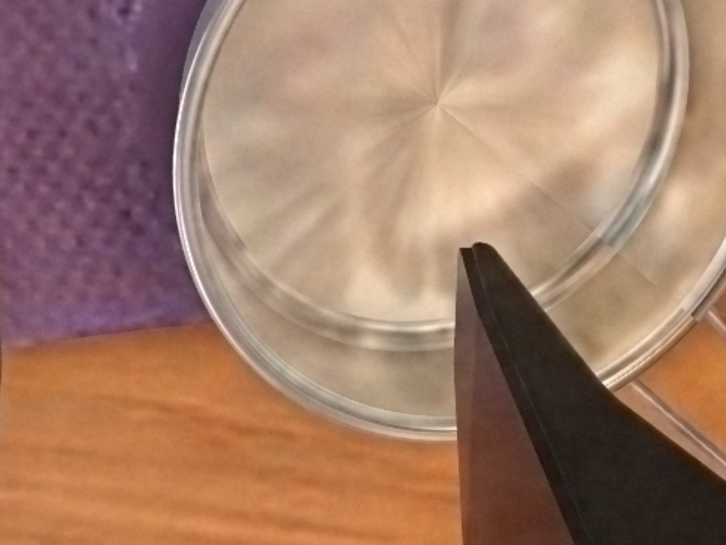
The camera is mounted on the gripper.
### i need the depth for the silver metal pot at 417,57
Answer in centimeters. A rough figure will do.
Somewhere near 25 centimeters.

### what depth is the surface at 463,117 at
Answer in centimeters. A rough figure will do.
Roughly 25 centimeters.

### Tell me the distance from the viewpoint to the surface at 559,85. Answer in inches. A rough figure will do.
Depth: 10 inches.

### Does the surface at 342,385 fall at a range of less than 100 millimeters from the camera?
No

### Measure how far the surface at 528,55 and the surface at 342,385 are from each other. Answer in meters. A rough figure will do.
That's roughly 0.06 meters.

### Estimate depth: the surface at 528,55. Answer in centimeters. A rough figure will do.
Close to 25 centimeters.

